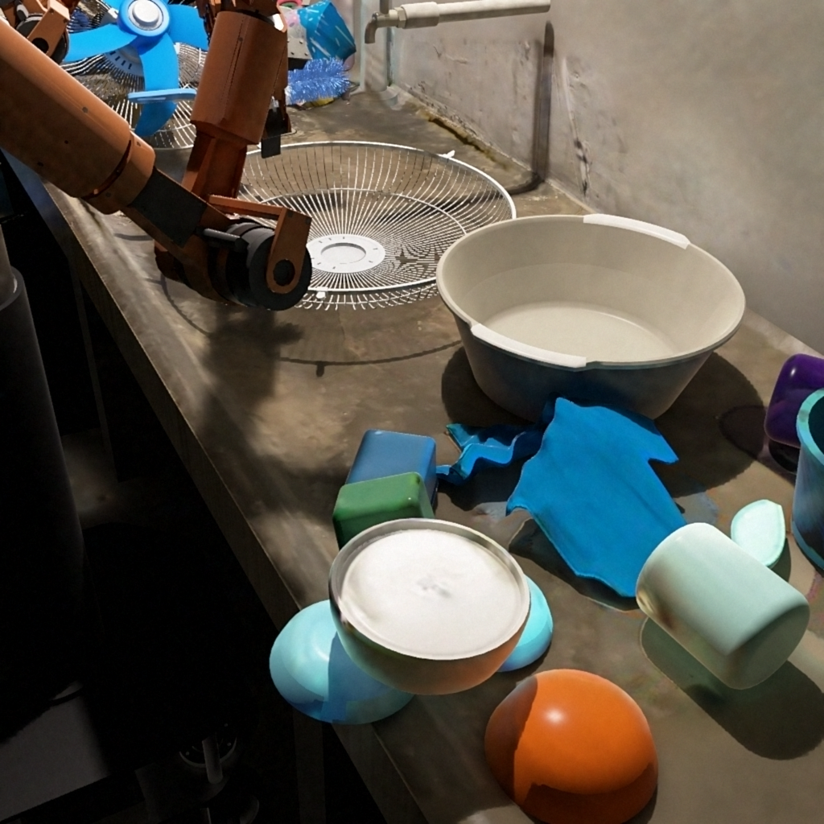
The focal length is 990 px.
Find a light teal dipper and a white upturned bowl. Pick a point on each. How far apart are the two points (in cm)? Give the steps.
Light teal dipper: pixel (684, 583), depth ≈ 72.6 cm
White upturned bowl: pixel (395, 599), depth ≈ 67.7 cm
Gap in the image plane ≈ 21.0 cm
Depth gap = 72.6 - 67.7 = 4.9 cm
Distance = sqrt(gap in the image plane^2 + depth gap^2) = sqrt(21.0^2 + 4.9^2) = 21.6 cm
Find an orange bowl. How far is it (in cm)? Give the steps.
Location: (608, 751)
Edge pixels: (484, 746), (654, 746)
Apparent size = 654 - 484 = 170 px
Real size ≈ 11.4 cm
Distance = focal length * real size / apparent size = 990 * 11.4 / 170 = 66.4 cm
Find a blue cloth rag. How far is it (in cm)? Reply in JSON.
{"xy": [594, 475], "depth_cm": 84.9}
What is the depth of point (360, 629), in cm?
64.6
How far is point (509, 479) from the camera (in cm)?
92.6
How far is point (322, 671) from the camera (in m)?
0.684
